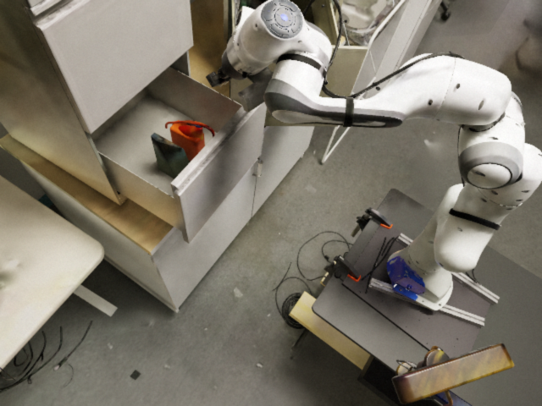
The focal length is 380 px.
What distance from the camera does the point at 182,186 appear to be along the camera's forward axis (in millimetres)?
857

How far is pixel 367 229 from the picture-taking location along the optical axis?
140.0cm

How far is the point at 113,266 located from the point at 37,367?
21.25 inches

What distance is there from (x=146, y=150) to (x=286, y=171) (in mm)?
1103

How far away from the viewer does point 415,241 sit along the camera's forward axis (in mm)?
1136

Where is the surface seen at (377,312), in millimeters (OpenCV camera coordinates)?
(349, 360, 1253)

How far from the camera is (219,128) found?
48.48 inches

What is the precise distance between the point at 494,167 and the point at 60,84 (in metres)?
0.819

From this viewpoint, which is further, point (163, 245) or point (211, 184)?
point (163, 245)

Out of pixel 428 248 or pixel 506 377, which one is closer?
pixel 428 248

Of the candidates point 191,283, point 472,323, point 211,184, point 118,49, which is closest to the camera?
point 118,49

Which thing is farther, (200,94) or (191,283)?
(191,283)

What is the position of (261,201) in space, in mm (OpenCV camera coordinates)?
(-53, -7, 2060)

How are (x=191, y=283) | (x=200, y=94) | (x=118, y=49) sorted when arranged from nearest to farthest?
(x=118, y=49) < (x=200, y=94) < (x=191, y=283)

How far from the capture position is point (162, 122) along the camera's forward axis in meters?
1.260

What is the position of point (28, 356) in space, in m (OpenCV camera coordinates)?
(-1.096, 0.694, 1.725)

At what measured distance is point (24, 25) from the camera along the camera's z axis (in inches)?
25.27

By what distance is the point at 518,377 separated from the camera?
3.929 ft

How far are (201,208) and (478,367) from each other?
2.345 ft

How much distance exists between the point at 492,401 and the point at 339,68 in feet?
3.568

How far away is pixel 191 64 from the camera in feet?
4.881

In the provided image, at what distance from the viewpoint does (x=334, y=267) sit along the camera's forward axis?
1.346 metres

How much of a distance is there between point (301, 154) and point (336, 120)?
5.197 ft
